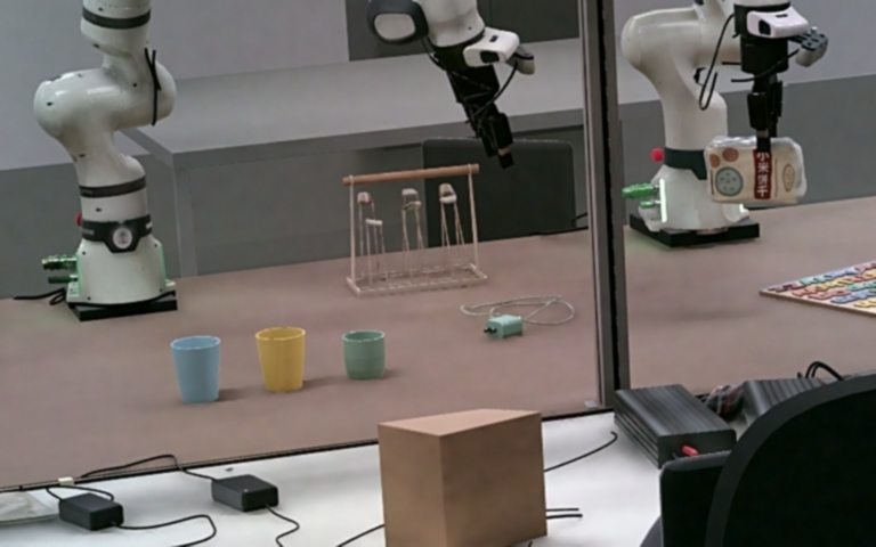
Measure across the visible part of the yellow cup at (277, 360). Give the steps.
Actual size ≈ 6.4 cm
Edges: (260, 360), (303, 360)
Size in the image = 303 - 260 = 43 px
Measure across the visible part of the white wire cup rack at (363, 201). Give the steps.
Actual size ≈ 20.6 cm
Edges: (407, 171), (419, 290)
Size in the image = √((419 - 407)² + (290 - 171)²) = 120 px
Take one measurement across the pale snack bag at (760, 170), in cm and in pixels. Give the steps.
Actual size ≈ 15.5 cm
Edges: (707, 170), (804, 170)
Size in the image = 804 - 707 = 97 px
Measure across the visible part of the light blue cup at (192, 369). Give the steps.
Actual size ≈ 6.5 cm
Edges: (175, 369), (220, 369)
Size in the image = 220 - 175 = 45 px
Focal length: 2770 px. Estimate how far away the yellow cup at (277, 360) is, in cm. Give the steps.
Depth = focal length × actual size / size in the image = 2770 × 6.4 / 43 = 412.3 cm
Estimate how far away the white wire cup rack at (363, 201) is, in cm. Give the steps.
Depth = focal length × actual size / size in the image = 2770 × 20.6 / 120 = 475.5 cm
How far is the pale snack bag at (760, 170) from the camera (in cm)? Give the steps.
Depth = focal length × actual size / size in the image = 2770 × 15.5 / 97 = 442.6 cm
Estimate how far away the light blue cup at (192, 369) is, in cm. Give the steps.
Depth = focal length × actual size / size in the image = 2770 × 6.5 / 45 = 400.1 cm
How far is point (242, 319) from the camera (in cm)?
458.0
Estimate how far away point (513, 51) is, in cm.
436.7
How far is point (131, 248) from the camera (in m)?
4.636
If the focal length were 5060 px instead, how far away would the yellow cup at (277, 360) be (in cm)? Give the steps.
Depth = focal length × actual size / size in the image = 5060 × 6.4 / 43 = 753.1 cm
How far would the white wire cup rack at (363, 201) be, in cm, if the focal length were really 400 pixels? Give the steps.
Depth = focal length × actual size / size in the image = 400 × 20.6 / 120 = 68.7 cm
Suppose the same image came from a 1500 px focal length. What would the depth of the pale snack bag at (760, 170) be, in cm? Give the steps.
Depth = focal length × actual size / size in the image = 1500 × 15.5 / 97 = 239.7 cm
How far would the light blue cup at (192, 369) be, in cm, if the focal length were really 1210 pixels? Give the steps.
Depth = focal length × actual size / size in the image = 1210 × 6.5 / 45 = 174.8 cm
